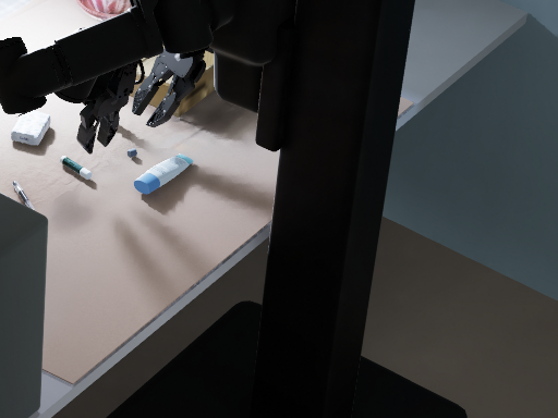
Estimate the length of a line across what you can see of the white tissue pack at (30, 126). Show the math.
Real size: about 6.0 cm
Edges: (16, 123), (45, 131)
Apparent size = sqrt((45 - 16)^2 + (131 - 123)^2) = 30 px
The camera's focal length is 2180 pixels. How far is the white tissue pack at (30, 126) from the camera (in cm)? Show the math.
Distance = focal length * real size / apparent size = 2180 * 6.0 / 30 = 436.0 cm
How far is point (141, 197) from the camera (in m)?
4.21
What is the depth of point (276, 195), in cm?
404.7
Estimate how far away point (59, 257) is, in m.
4.04
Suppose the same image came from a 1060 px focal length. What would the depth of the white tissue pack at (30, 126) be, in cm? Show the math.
Distance = focal length * real size / apparent size = 1060 * 6.0 / 30 = 212.0 cm
